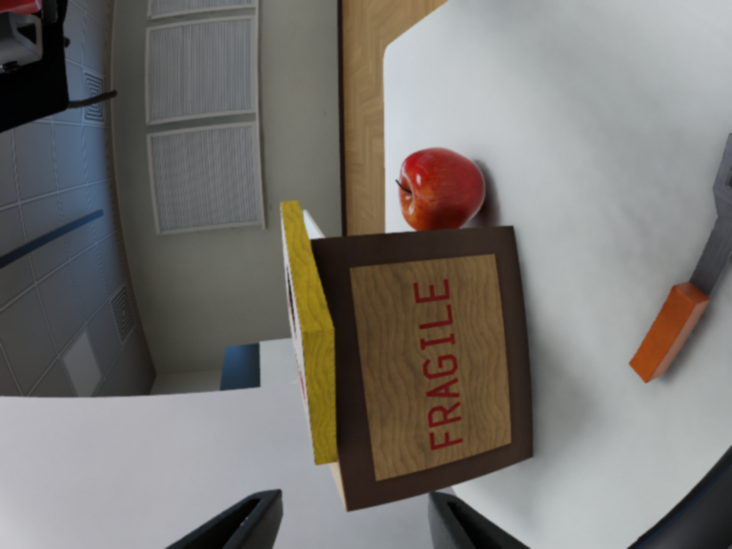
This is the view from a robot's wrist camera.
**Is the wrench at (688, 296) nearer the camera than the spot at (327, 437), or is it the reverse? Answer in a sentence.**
Of the two, the wrench at (688, 296) and the spot at (327, 437), the one nearest the camera is the wrench at (688, 296).

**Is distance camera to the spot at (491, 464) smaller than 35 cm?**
Yes.

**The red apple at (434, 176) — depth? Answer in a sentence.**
The red apple at (434, 176) has a depth from the camera of 29.7 cm.

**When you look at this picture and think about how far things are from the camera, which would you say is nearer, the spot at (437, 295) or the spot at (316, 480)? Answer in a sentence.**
When the spot at (437, 295) and the spot at (316, 480) are compared by distance to the camera, the closer is the spot at (437, 295).

